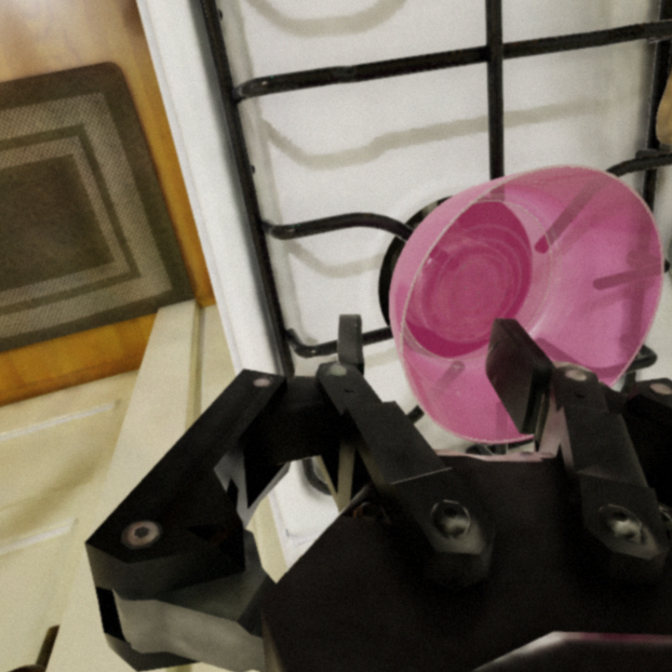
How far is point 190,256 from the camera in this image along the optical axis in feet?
3.664

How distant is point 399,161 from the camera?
265mm

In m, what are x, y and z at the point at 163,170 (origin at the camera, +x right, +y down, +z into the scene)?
(-0.366, -0.352, 1.044)

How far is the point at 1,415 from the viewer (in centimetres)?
108.9

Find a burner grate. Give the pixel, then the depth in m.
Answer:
(623, 35), 0.219 m

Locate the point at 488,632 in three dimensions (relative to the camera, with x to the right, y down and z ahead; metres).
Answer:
(0.021, 0.040, 0.067)

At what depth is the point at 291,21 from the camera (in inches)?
9.04

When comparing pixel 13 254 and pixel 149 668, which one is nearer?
pixel 149 668

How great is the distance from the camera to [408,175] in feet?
0.884

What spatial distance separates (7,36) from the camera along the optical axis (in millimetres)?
908

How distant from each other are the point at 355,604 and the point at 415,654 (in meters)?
0.010

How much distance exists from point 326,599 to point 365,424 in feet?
0.112

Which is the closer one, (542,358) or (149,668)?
(149,668)

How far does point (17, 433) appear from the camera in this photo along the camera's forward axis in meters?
1.005

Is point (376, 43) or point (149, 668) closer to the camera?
point (149, 668)

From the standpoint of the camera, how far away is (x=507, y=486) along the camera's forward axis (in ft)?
0.303

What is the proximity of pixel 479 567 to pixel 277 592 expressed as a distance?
1.16 inches

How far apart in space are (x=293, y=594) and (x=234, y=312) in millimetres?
189
